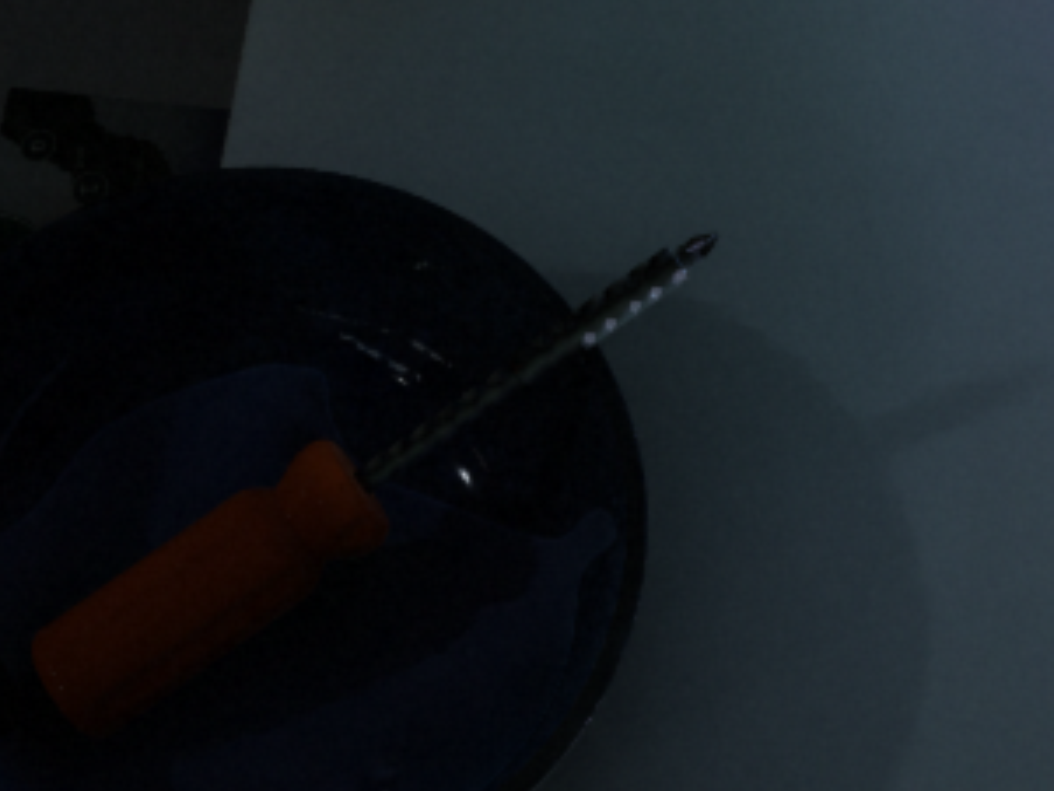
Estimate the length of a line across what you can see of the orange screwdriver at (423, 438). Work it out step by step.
Physical size ≈ 19.0 cm
Opposite edges: (53, 698), (717, 233)
Apparent size = √((717 - 53)² + (698 - 233)²) = 811 px
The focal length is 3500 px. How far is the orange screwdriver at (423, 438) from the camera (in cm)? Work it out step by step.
Distance = focal length × physical size / apparent size = 3500 × 19.0 / 811 = 82.0 cm
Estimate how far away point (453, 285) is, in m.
0.866
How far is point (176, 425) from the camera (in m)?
0.884
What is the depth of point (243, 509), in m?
0.824
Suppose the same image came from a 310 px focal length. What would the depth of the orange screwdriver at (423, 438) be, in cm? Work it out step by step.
Distance = focal length × physical size / apparent size = 310 × 19.0 / 811 = 7.3 cm
